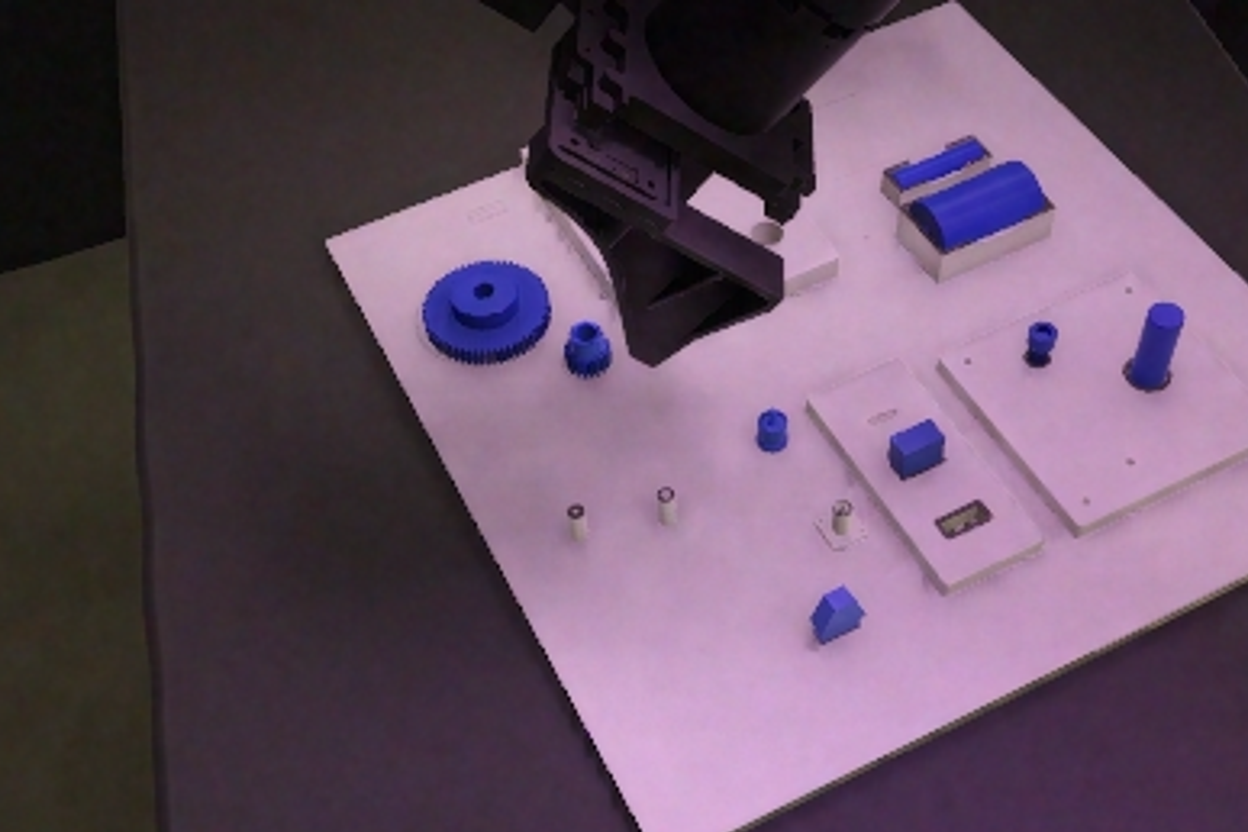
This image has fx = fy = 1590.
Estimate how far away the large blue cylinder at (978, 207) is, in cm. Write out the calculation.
Real size ≈ 6.0 cm
Edge pixels: (925, 230), (1038, 182)
Size in pixels = √((1038 - 925)² + (230 - 182)²) = 123 px
Depth = focal length × real size / size in pixels = 1590 × 6.0 / 123 = 77.6 cm
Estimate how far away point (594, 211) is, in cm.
53.2
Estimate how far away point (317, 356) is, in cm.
78.4
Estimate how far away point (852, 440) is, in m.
0.712
